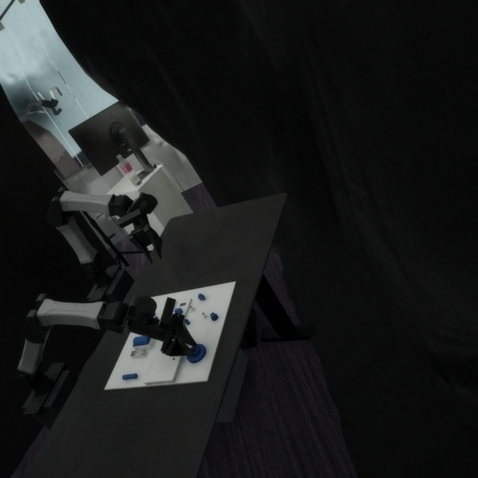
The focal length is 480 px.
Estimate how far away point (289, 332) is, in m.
2.295
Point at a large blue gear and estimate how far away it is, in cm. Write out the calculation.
Pixel: (198, 352)
Opposite edges: (188, 361), (203, 346)
Size in pixels = sqrt((203 - 188)**2 + (361 - 346)**2) = 21 px
True size ~ 6.2 cm
Distance = focal length * true size / size in pixels = 480 * 6.2 / 21 = 141.7 cm
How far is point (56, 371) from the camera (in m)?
1.690
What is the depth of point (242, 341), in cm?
237.9
